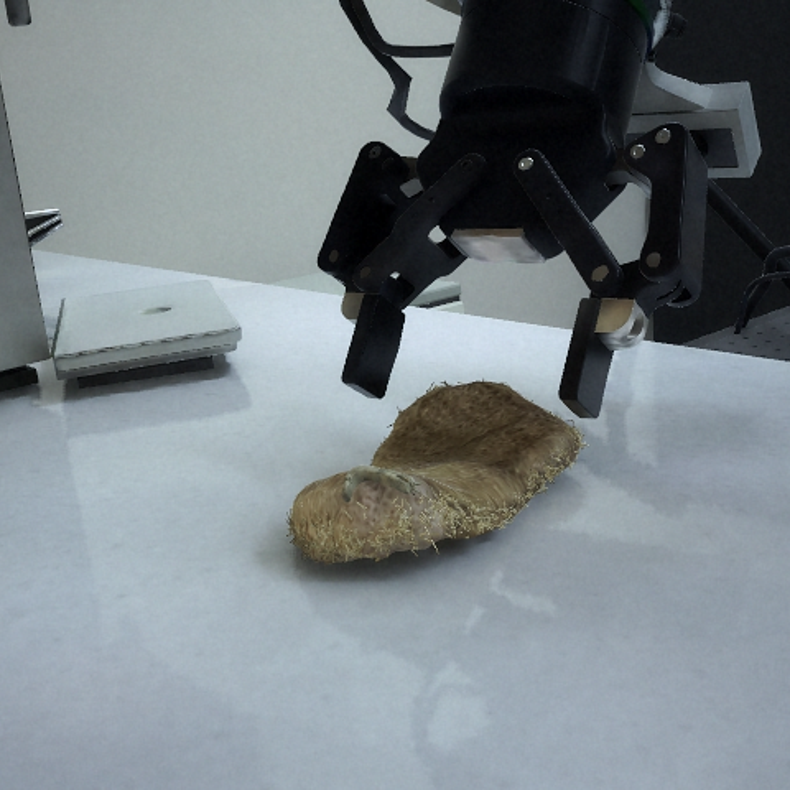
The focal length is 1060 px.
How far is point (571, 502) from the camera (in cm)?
36.9
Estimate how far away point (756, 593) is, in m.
0.296
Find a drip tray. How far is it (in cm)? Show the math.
Pixel: (145, 341)
Endpoints: (52, 346), (236, 320)
Span in pixels = √((236 - 52)² + (346 - 320)²) = 186 px
Actual span ≈ 10.0 cm
Depth = focal length · actual span / span in pixels = 1060 · 10.0 / 186 = 57.0 cm
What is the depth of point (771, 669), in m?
0.259
